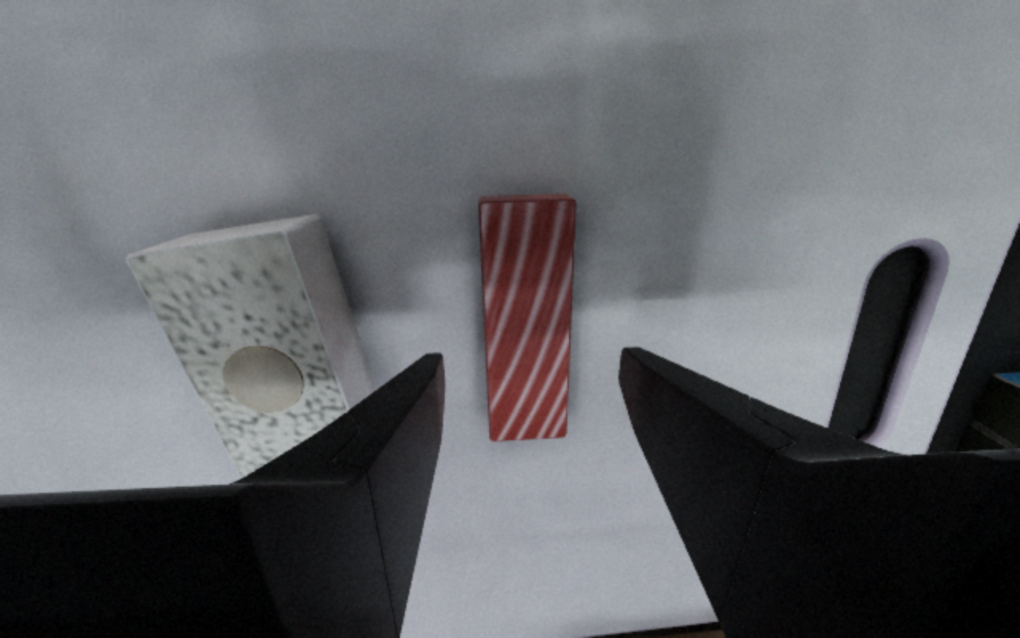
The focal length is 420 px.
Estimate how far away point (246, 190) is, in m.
0.111
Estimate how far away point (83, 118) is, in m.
0.102
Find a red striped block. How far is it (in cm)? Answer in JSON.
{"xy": [534, 303], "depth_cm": 11.7}
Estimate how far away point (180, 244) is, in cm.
9.5
